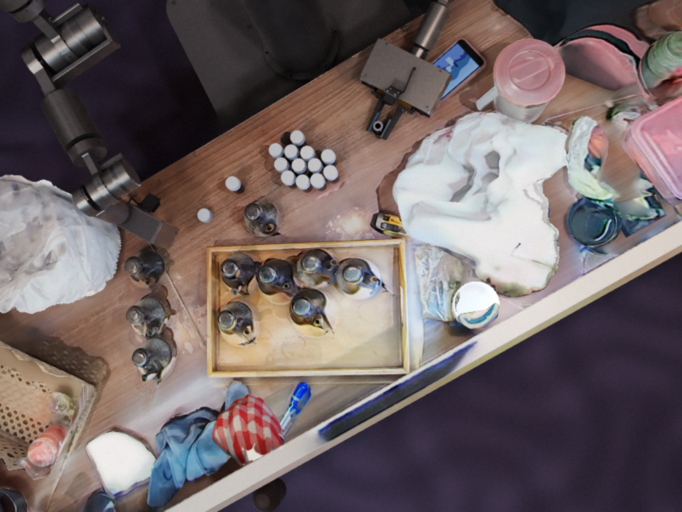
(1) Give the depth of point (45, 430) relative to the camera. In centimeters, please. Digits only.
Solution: 140
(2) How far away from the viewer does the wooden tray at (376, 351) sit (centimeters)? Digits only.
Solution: 133
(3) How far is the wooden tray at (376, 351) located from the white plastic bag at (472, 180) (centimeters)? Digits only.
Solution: 37
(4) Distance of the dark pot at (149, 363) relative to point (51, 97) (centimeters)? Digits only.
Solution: 51
